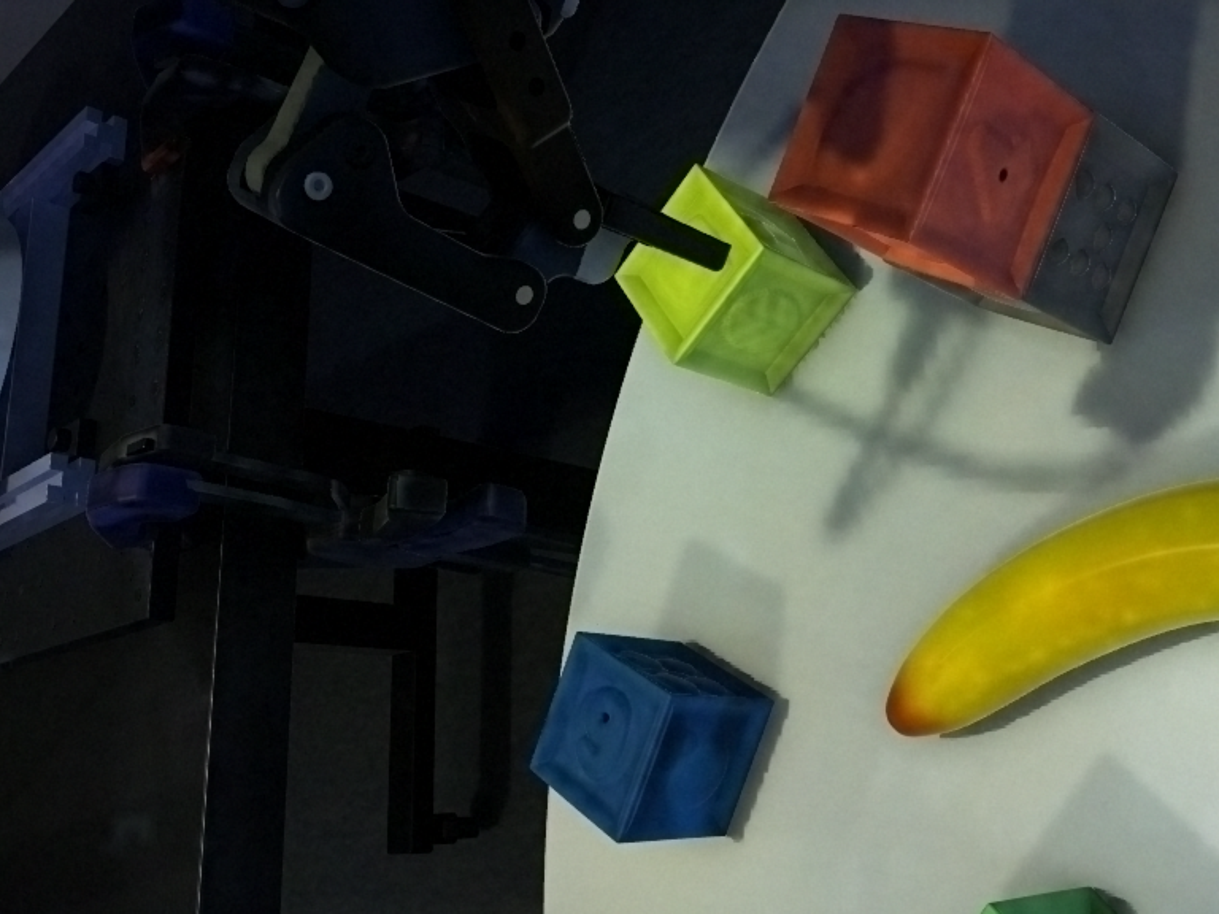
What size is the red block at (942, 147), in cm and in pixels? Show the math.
True size ≈ 7.5 cm
Edge pixels: (806, 95), (1063, 194)
Size in the image = √((1063 - 806)² + (194 - 95)²) = 275 px
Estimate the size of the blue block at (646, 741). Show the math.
True size ≈ 7.4 cm
Edge pixels: (551, 706), (745, 777)
Size in the image = √((745 - 551)² + (777 - 706)²) = 207 px
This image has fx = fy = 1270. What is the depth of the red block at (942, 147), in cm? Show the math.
Depth = focal length × true size / size in the image = 1270 × 7.5 / 275 = 34.6 cm
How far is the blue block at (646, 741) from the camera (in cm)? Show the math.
Depth = focal length × true size / size in the image = 1270 × 7.4 / 207 = 45.4 cm
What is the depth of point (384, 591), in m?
2.020
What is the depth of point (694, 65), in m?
1.705
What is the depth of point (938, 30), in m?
0.316
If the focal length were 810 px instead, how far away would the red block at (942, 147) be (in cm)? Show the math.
Depth = focal length × true size / size in the image = 810 × 7.5 / 275 = 22.1 cm
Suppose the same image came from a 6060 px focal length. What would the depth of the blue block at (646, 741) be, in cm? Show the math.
Depth = focal length × true size / size in the image = 6060 × 7.4 / 207 = 216.6 cm
